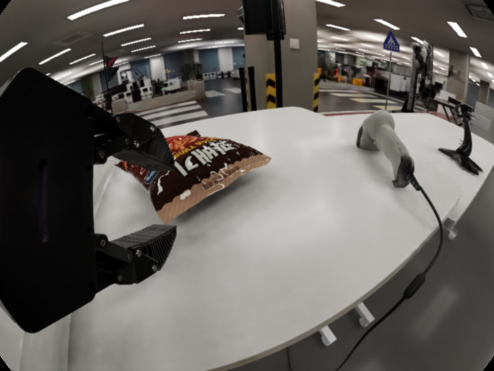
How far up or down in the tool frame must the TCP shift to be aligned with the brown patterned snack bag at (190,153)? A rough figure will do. up by 5 cm
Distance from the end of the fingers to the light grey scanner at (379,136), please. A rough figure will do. approximately 33 cm
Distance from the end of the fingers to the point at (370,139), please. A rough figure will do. approximately 35 cm
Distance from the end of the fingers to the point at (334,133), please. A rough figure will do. approximately 40 cm
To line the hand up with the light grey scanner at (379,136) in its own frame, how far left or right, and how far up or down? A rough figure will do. right by 29 cm / up by 10 cm
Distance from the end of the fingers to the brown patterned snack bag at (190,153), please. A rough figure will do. approximately 7 cm
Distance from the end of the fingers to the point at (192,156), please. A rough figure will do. approximately 7 cm
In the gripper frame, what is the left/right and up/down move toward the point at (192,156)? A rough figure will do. right by 1 cm / up by 5 cm
